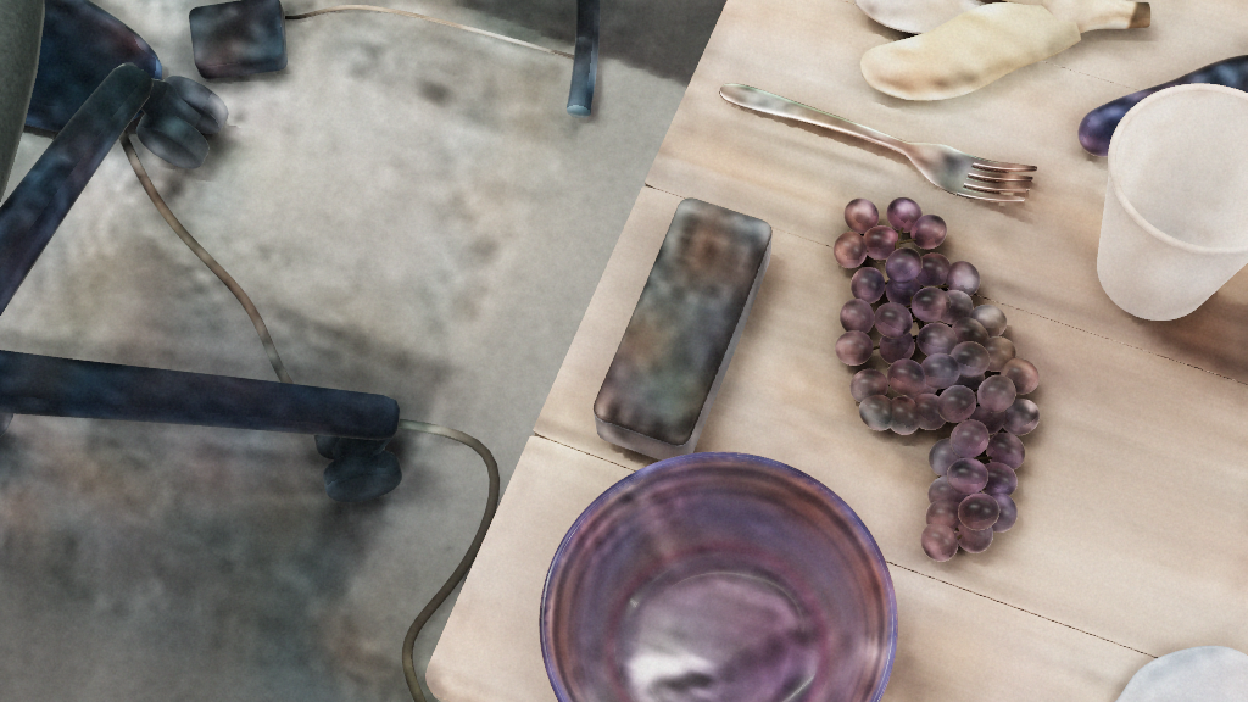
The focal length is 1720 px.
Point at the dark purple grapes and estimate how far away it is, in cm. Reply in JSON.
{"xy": [946, 361], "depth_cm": 84.6}
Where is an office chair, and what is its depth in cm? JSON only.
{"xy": [137, 395], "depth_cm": 123.0}
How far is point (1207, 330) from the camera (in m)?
0.880
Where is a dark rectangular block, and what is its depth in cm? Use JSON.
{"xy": [658, 358], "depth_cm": 85.2}
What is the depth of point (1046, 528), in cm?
84.1
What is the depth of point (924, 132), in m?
0.935
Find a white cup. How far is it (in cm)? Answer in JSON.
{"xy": [1182, 189], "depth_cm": 87.5}
